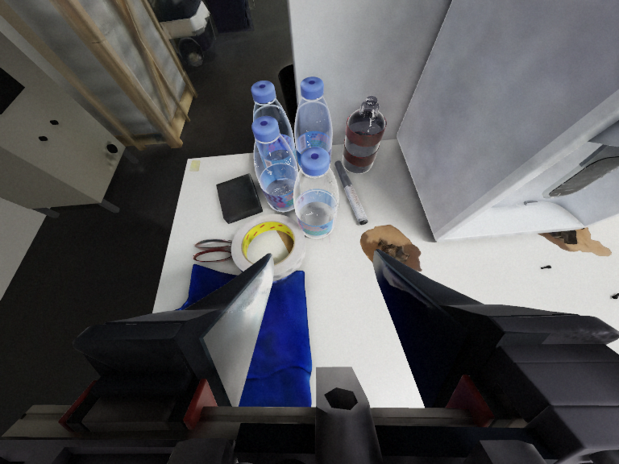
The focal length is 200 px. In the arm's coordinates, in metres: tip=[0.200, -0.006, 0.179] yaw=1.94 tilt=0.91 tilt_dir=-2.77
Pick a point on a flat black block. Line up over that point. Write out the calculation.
Flat black block: at (233, 197)
Going straight down, the gripper lands at: (321, 296)
Offset right in the picture ≈ -0.152 m
Offset up in the picture ≈ 0.172 m
Picture right, in the arm's axes = (cos(yaw), sin(yaw)) = (cos(1.94), sin(1.94)) = (-0.361, 0.933)
Picture up, in the arm's axes = (-sin(yaw), cos(yaw)) = (-0.933, -0.361)
Move = offset right × picture right + offset up × picture up = -0.152 × (-0.361, 0.933) + 0.172 × (-0.933, -0.361) = (-0.106, -0.204) m
Goal = tip + move = (0.200, -0.006) + (-0.106, -0.204) = (0.094, -0.210) m
Length of the move = √((-0.106)² + (-0.204)²) = 0.230 m
Lined up before moving (within 0.02 m)? 0.230 ≥ 0.02, so no
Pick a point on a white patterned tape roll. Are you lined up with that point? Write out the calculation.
White patterned tape roll: at (238, 248)
Going straight down, the gripper lands at: (321, 296)
Offset right in the picture ≈ -0.122 m
Offset up in the picture ≈ 0.068 m
Picture right, in the arm's axes = (cos(yaw), sin(yaw)) = (cos(1.94), sin(1.94)) = (-0.361, 0.933)
Picture up, in the arm's axes = (-sin(yaw), cos(yaw)) = (-0.933, -0.361)
Move = offset right × picture right + offset up × picture up = -0.122 × (-0.361, 0.933) + 0.068 × (-0.933, -0.361) = (-0.019, -0.138) m
Goal = tip + move = (0.200, -0.006) + (-0.019, -0.138) = (0.181, -0.144) m
Length of the move = √((-0.019)² + (-0.138)²) = 0.139 m
Lined up (within 0.02 m)? 0.139 ≥ 0.02, so no
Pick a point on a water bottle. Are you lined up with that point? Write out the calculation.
Water bottle: at (267, 155)
Going straight down, the gripper lands at: (321, 296)
Offset right in the picture ≈ -0.063 m
Offset up in the picture ≈ 0.157 m
Picture right, in the arm's axes = (cos(yaw), sin(yaw)) = (cos(1.94), sin(1.94)) = (-0.361, 0.933)
Picture up, in the arm's axes = (-sin(yaw), cos(yaw)) = (-0.933, -0.361)
Move = offset right × picture right + offset up × picture up = -0.063 × (-0.361, 0.933) + 0.157 × (-0.933, -0.361) = (-0.124, -0.115) m
Goal = tip + move = (0.200, -0.006) + (-0.124, -0.115) = (0.076, -0.121) m
Length of the move = √((-0.124)² + (-0.115)²) = 0.169 m
Lined up (within 0.02 m)? 0.169 ≥ 0.02, so no
